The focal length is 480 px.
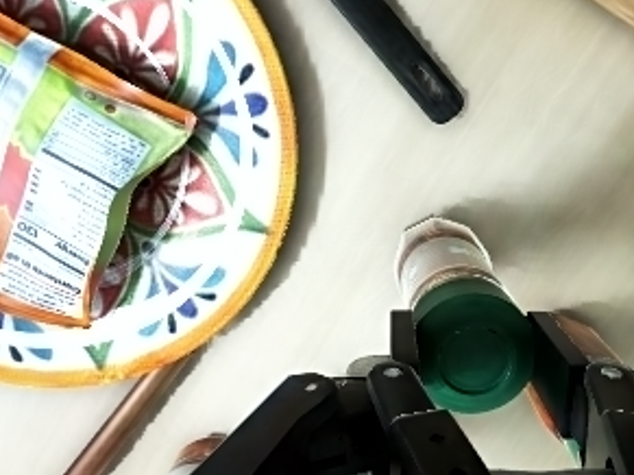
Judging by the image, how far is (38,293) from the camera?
270mm

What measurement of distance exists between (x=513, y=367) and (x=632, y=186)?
16.5 cm

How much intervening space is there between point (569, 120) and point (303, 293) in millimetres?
176

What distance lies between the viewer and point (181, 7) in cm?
23.8

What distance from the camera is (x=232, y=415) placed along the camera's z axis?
1.028 feet

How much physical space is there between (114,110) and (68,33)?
55mm

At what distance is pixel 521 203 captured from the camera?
0.25 metres

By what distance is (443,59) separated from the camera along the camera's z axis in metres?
0.24

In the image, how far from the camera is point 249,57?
0.779ft

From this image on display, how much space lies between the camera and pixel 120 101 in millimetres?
239

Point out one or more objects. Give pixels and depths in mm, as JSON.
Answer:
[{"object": "green capped jar", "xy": [428, 251], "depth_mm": 201}]

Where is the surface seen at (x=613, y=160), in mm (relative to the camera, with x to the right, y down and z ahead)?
(164, -43, 240)

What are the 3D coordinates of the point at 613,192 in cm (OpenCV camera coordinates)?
(16.7, -2.5, 24.5)

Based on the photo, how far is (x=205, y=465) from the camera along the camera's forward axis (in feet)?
0.31

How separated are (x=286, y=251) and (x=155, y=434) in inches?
5.59
